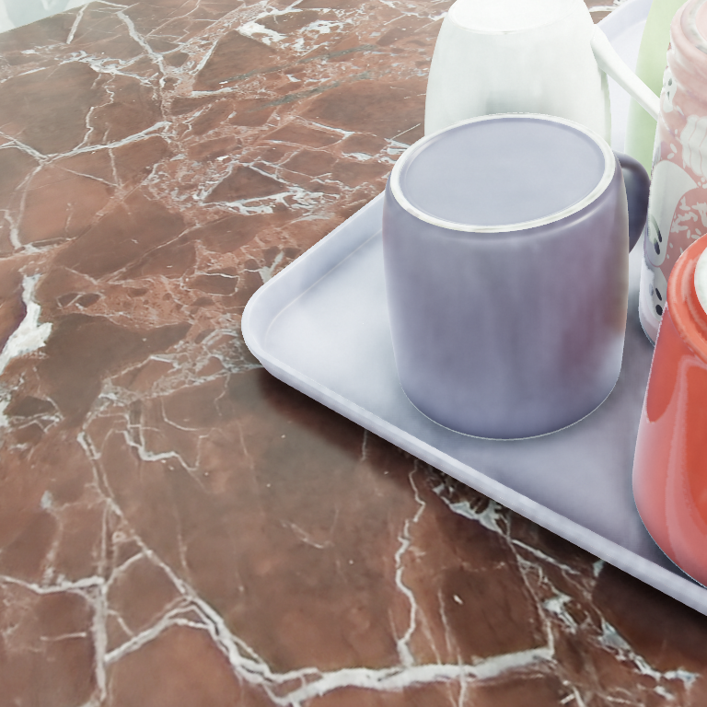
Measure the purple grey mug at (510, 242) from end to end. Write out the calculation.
Actual size ≈ 11.6 cm
Opposite edges: (489, 439), (525, 113)
Apparent size = √((525 − 489)² + (439 − 113)²) = 328 px
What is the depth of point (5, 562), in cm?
31.5
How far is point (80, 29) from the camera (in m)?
0.708
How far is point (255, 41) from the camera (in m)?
0.626
